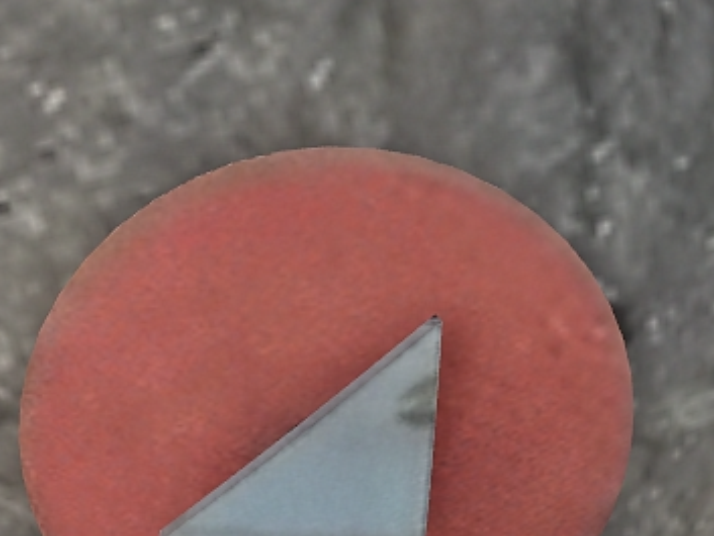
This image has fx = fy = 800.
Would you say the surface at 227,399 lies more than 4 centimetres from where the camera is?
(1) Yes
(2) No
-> 1
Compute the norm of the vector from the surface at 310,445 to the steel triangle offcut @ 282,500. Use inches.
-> 0.3 inches.
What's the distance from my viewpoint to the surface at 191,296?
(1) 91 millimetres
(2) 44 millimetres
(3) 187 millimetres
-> 1
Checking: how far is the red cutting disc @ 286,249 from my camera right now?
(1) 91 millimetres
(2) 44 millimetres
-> 1
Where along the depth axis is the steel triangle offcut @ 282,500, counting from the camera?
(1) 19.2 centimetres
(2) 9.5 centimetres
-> 2
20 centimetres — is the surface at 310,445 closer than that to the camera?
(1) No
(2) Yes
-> 2
